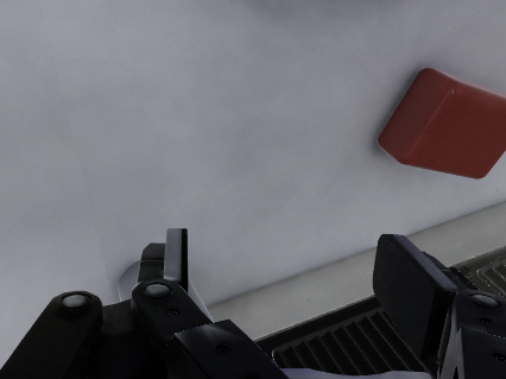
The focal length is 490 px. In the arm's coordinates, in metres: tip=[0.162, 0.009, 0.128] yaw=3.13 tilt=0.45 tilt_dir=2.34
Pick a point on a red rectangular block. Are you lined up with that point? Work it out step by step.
Red rectangular block: pixel (474, 114)
Where the gripper would land: (152, 76)
Gap right in the picture ≈ 0.218 m
Gap up in the picture ≈ -0.036 m
Picture right, in the arm's axes = (cos(yaw), sin(yaw)) = (cos(3.13), sin(3.13)) = (-1.000, 0.012)
Picture up, in the arm's axes = (-sin(yaw), cos(yaw)) = (-0.012, -1.000)
Move = gap right × picture right + gap up × picture up = 0.218 × (-1.000, 0.012) + (-0.036) × (-0.012, -1.000) = (-0.218, 0.039) m
Target = tip + move = (0.162, 0.009) + (-0.218, 0.039) = (-0.056, 0.048) m
Length of the move = √((-0.218)² + 0.039²) = 0.221 m
Lined up (within 0.02 m)? 0.221 ≥ 0.02, so no
